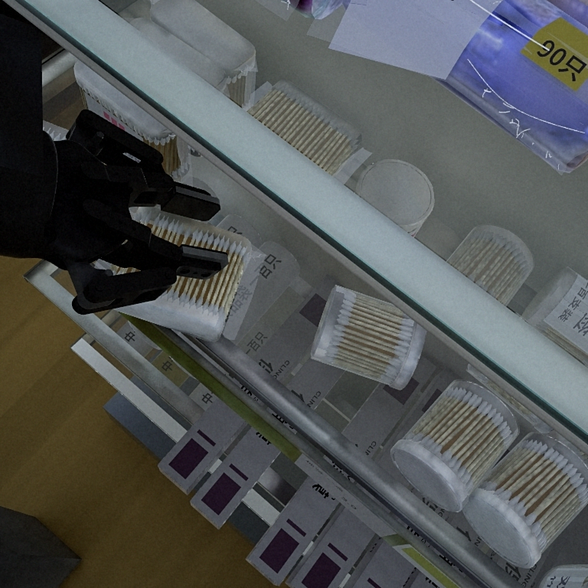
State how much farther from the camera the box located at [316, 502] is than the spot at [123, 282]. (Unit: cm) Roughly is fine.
30 centimeters
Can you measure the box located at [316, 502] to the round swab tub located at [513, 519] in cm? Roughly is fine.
30 centimeters
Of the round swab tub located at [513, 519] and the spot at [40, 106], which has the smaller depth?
The spot at [40, 106]
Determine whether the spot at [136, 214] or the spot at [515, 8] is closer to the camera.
The spot at [515, 8]
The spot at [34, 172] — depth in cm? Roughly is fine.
27 centimeters
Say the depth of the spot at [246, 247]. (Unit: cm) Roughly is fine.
47 centimeters
